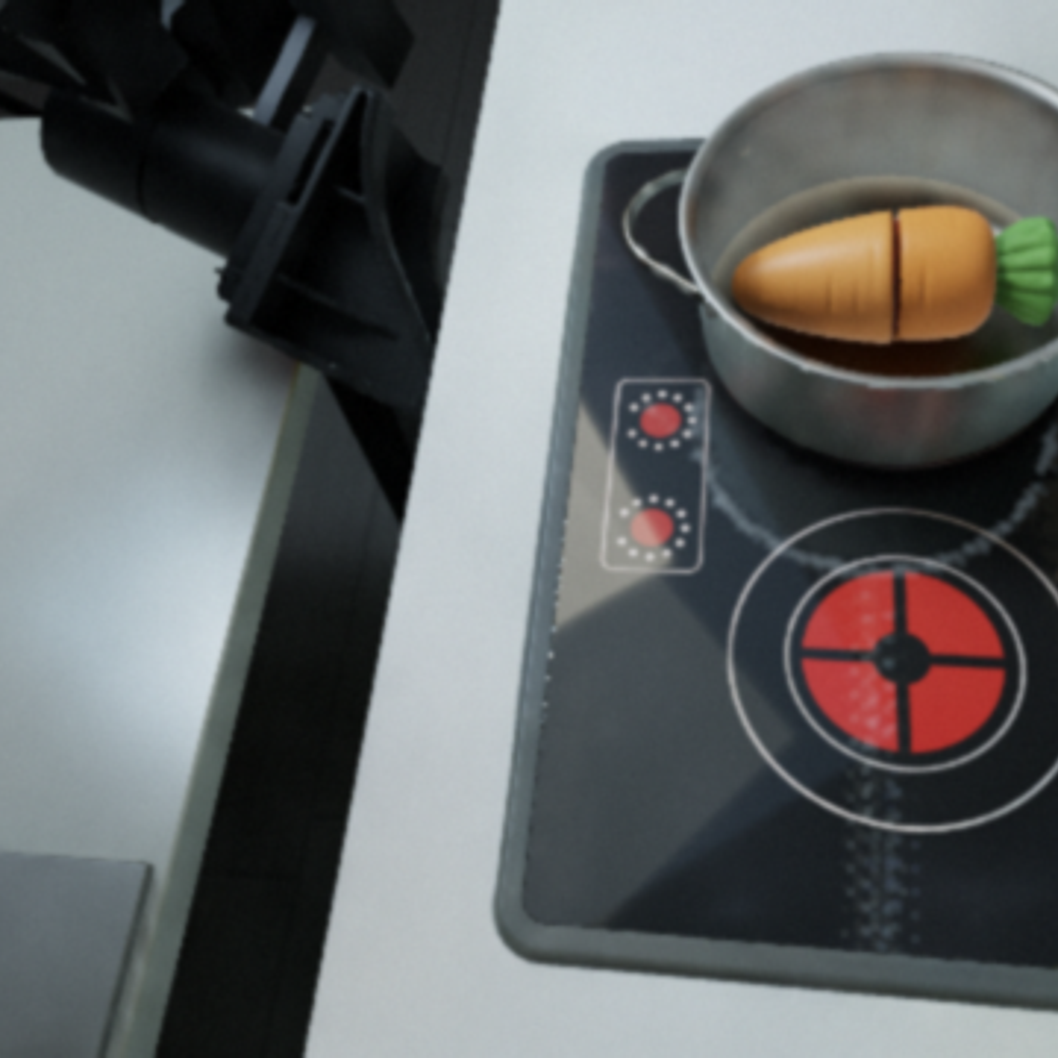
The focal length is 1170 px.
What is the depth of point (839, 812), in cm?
29.1
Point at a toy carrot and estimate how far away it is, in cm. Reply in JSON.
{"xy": [839, 283], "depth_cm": 33.0}
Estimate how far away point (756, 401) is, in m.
0.332
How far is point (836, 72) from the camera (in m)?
0.345
